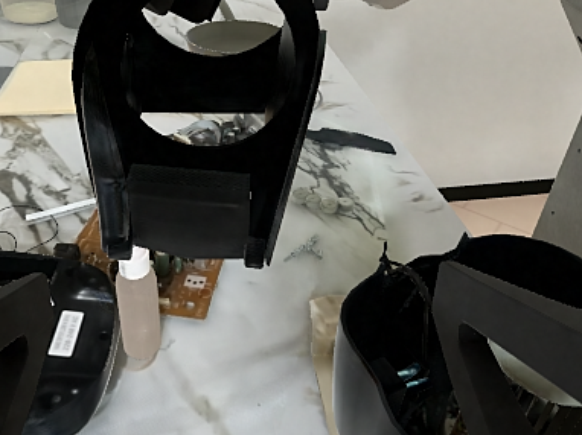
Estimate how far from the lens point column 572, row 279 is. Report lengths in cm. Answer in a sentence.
Point column 572, row 279 lies at roughly 36.4 cm from the camera.
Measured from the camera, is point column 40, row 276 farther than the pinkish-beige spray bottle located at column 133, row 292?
No.
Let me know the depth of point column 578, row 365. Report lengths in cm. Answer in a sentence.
The distance from the camera to point column 578, row 365 is 7.8 cm.
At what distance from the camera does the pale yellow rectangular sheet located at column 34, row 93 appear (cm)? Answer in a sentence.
The pale yellow rectangular sheet located at column 34, row 93 has a depth from the camera of 81.3 cm.
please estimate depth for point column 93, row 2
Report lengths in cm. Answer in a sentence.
In camera coordinates, point column 93, row 2 has a depth of 15.4 cm.
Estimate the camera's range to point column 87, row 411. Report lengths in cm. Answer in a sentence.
The distance between the camera and point column 87, row 411 comes out to 35.5 cm.
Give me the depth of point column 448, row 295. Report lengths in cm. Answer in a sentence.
The estimated depth of point column 448, row 295 from the camera is 12.0 cm.
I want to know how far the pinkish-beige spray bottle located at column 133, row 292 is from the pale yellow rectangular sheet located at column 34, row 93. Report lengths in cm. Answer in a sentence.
A string stretched from the pinkish-beige spray bottle located at column 133, row 292 to the pale yellow rectangular sheet located at column 34, row 93 would measure 57.8 cm.
